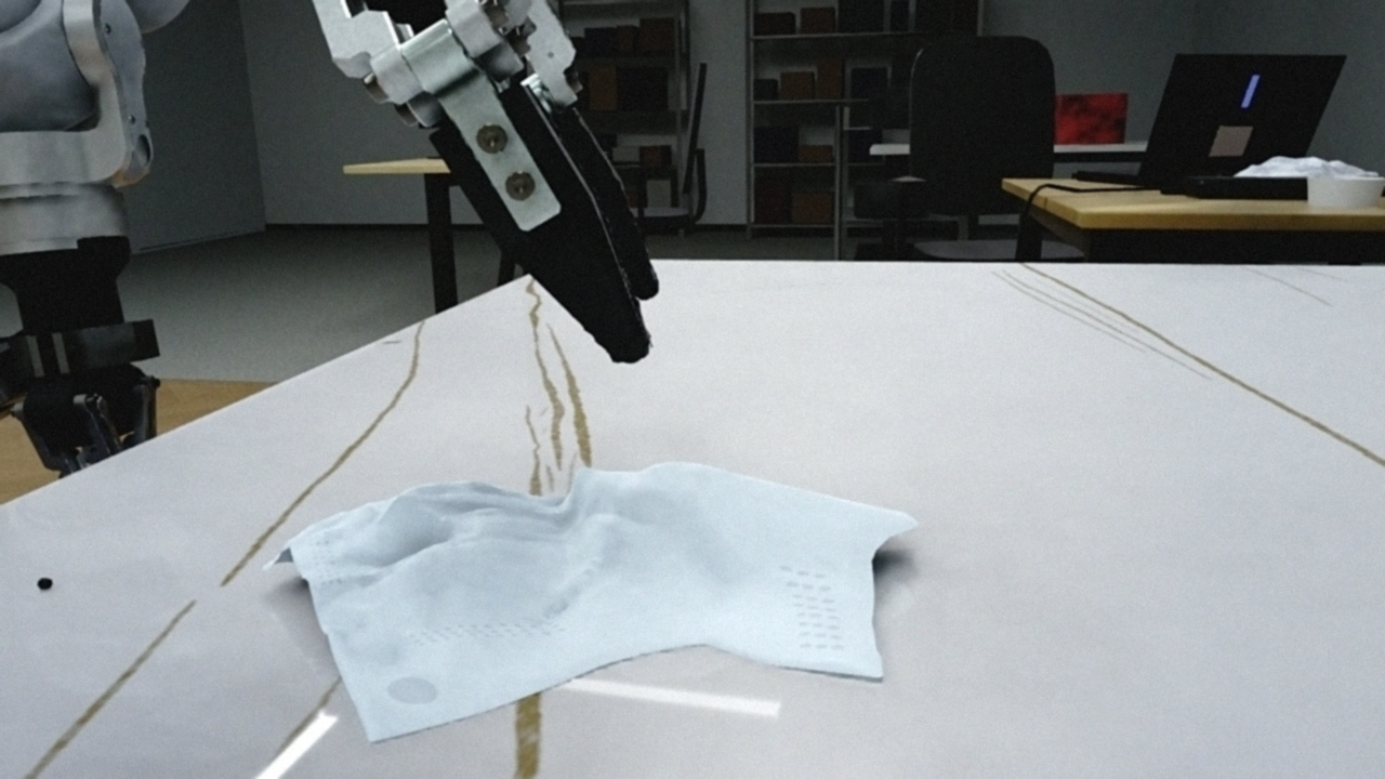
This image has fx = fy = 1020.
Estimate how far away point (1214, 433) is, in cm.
39.5
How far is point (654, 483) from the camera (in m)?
0.268
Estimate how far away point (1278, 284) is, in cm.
72.8
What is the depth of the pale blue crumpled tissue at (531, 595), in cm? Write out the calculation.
Real size ≈ 13.8 cm
Edge pixels: (319, 622), (875, 552)
Apparent size = √((875 - 319)² + (622 - 552)²) = 560 px
Depth = focal length · real size / apparent size = 1020 · 13.8 / 560 = 25.1 cm
